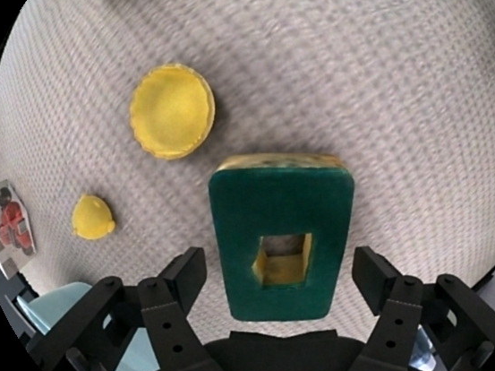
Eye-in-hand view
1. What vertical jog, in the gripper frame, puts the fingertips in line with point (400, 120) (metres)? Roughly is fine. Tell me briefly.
Go 0.08 m up.
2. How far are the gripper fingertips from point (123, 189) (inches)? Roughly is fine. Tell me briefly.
The separation between the fingertips and point (123, 189) measures 5 in.
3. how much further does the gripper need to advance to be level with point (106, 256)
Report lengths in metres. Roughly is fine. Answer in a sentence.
The axial distance from the jaws to point (106, 256) is 0.03 m.
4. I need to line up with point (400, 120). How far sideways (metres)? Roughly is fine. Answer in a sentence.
Relative to the jaws, the side-to-side position of point (400, 120) is 0.08 m to the right.
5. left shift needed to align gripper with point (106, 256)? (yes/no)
yes
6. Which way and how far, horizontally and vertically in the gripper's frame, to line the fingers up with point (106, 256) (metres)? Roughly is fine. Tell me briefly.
It's 0.17 m to the left and 0.03 m down.
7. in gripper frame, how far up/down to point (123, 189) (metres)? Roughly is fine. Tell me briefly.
Go 0.04 m up.
